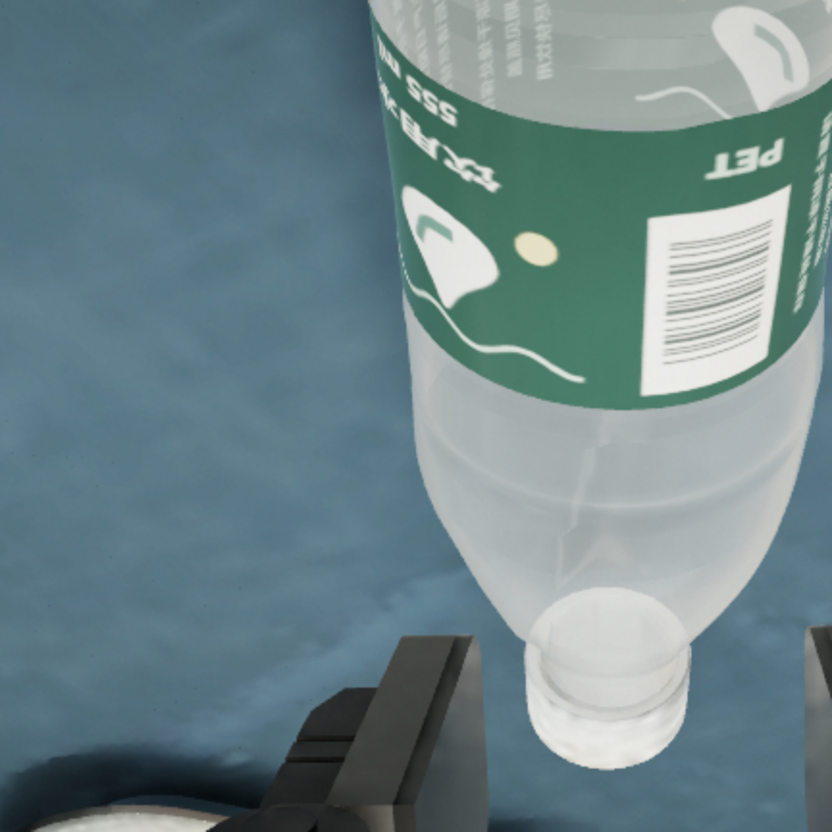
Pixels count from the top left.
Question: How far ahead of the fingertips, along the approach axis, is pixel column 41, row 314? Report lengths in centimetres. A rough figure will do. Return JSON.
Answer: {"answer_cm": 15}

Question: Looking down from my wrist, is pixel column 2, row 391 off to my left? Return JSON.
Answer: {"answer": true}

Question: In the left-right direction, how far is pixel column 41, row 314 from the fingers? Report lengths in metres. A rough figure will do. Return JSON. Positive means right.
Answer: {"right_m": -0.11}

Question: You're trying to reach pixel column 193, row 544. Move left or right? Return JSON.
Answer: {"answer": "left"}

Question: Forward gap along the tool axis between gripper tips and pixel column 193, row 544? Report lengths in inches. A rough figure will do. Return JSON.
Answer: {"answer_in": 7}

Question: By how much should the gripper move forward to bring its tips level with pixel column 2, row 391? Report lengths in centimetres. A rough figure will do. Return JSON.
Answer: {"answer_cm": 16}

